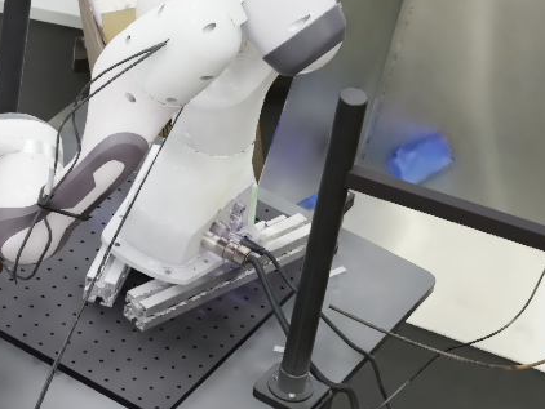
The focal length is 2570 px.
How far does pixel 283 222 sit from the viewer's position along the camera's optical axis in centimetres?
345.8

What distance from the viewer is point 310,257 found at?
10.220 ft

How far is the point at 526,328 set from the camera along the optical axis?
14.960ft

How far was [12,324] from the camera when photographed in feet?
10.741

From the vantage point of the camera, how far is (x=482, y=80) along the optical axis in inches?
178.76

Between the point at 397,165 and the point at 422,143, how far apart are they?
6.5 centimetres

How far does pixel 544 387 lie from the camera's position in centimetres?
450.7

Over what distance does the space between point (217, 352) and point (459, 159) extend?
54.83 inches

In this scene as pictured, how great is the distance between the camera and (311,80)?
4420mm

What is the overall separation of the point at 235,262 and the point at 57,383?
28.4cm

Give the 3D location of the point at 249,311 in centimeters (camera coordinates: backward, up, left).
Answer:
(-336.8, -14.0, 3.0)

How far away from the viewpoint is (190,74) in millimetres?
2844

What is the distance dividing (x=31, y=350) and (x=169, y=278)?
20.2cm

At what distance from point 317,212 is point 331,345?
1.096 ft

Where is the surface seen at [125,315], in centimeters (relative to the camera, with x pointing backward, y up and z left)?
(-331.9, -14.4, 19.0)

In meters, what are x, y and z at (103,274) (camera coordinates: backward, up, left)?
(-3.335, -0.091, 0.219)

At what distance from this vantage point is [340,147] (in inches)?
118.39
